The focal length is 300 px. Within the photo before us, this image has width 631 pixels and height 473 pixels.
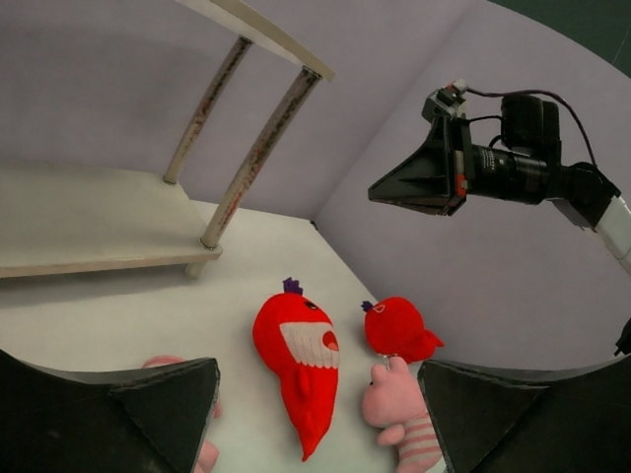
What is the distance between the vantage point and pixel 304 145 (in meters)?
0.707

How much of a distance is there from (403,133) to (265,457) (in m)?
0.809

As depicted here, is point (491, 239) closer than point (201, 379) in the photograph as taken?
No

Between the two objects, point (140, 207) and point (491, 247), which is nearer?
point (140, 207)

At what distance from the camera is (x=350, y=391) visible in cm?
42.8

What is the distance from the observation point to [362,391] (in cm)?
44.2

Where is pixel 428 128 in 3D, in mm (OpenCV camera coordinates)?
(310, -296, 741)

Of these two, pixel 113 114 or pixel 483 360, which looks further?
pixel 483 360

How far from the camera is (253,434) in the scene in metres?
0.283

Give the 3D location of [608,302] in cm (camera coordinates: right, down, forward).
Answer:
(66.8, 14.9, 43.2)

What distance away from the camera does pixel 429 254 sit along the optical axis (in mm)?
728

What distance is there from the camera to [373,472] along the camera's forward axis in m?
0.312

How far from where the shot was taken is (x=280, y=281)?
565mm

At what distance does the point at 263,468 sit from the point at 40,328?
28.3 centimetres

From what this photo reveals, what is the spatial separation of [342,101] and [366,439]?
696 mm

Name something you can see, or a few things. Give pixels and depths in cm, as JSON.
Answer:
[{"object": "red stuffed toy", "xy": [276, 330], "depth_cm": 34.5}]

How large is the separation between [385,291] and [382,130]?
46.5 centimetres

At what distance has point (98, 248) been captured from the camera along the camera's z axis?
27.1 centimetres
